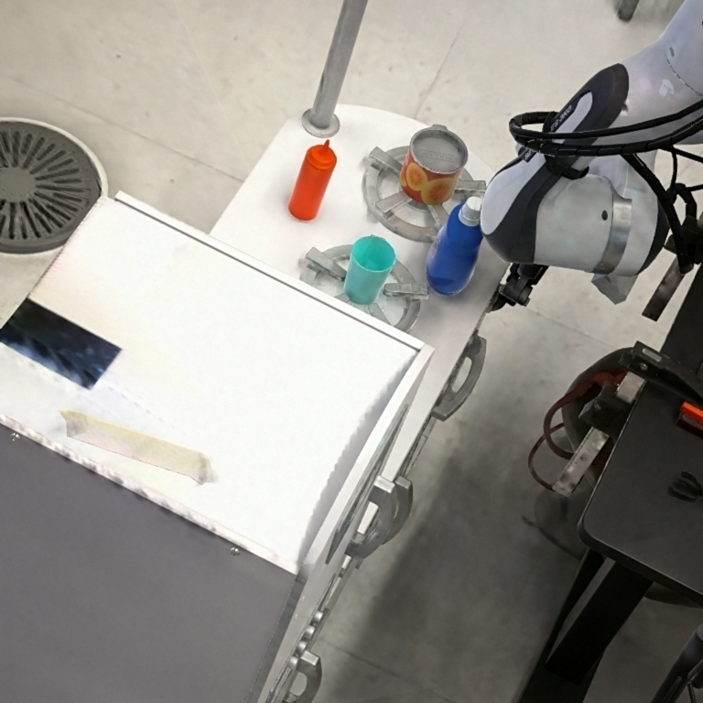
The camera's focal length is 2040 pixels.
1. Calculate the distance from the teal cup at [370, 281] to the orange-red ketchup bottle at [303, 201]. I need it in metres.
0.14 m
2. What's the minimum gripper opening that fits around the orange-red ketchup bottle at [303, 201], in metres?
0.03 m
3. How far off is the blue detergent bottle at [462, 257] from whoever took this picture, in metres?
2.18 m
